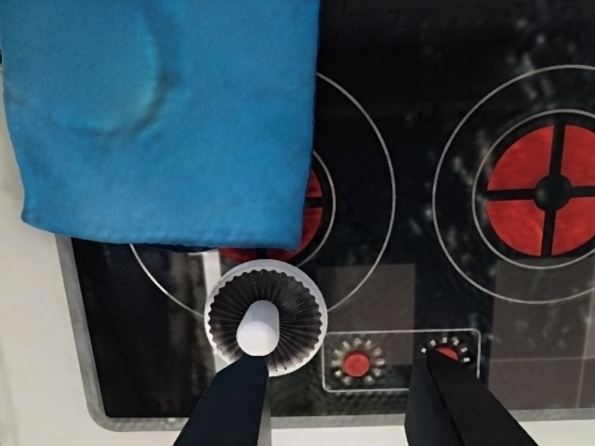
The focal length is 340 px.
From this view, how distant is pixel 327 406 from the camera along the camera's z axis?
0.153 m

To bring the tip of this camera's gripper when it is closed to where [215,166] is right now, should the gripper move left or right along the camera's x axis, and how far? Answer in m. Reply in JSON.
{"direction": "left", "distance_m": 0.039}

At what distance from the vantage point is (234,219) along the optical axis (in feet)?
0.420

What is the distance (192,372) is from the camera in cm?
15.0

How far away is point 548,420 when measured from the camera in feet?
0.500

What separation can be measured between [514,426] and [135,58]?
144 mm

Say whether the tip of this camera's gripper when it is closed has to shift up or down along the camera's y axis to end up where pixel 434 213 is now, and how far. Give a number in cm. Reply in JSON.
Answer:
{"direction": "up", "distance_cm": 4.4}

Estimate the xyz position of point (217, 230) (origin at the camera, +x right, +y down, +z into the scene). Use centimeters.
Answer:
(-3.0, 0.3, 12.9)

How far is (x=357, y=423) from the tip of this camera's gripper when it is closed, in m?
0.085

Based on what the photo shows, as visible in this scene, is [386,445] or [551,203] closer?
[551,203]

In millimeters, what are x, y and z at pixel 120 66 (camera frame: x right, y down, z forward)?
(-61, -54, 117)

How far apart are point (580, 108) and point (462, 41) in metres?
0.050

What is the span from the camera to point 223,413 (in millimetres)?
65

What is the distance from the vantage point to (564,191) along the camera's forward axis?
13.1 centimetres

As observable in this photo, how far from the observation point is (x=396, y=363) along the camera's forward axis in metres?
0.148

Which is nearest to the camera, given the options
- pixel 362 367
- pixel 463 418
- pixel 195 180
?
pixel 463 418

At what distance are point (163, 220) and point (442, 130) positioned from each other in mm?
109

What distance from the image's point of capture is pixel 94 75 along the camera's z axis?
118 millimetres

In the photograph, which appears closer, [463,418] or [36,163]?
[463,418]

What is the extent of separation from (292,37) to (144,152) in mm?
66

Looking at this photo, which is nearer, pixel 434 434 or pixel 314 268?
pixel 434 434

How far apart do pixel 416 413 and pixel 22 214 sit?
14.8 cm

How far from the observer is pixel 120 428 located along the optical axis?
0.157 meters

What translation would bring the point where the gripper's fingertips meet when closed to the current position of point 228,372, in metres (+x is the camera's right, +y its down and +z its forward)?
(-0.024, -0.008, -0.012)

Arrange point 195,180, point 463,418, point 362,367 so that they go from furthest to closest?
point 362,367
point 195,180
point 463,418

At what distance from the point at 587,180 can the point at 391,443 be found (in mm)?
141

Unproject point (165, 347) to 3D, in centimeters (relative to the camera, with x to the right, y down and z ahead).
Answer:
(-5.7, 5.4, 14.8)
